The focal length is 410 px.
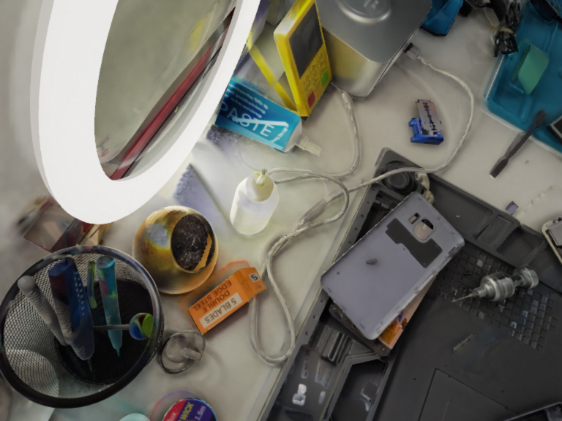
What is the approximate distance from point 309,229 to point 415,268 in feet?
0.35

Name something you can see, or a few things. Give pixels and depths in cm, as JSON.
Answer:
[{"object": "ring light", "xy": [77, 31], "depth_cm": 15.3}, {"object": "yellow card reader", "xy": [303, 76], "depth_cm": 38.5}, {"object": "lavender phone back cover", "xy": [362, 284], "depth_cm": 37.0}]

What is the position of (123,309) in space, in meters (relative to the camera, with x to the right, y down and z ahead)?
(-0.129, 0.081, 0.339)

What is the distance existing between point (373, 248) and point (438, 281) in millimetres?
77

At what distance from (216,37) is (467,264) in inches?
12.87

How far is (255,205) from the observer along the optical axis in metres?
0.32

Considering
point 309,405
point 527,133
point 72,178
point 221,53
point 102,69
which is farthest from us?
point 527,133

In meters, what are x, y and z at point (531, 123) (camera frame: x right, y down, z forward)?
(0.295, -0.103, 0.486)

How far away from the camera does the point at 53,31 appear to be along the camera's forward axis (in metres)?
0.15

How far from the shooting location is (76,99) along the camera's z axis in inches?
6.72

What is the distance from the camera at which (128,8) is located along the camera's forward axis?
0.24 metres

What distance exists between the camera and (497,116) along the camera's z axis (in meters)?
0.48

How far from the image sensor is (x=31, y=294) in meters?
0.24

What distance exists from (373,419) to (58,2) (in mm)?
357

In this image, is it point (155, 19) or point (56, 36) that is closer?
point (56, 36)

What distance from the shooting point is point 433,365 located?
1.219 ft

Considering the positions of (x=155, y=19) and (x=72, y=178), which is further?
(x=155, y=19)

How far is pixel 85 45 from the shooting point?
0.16 m
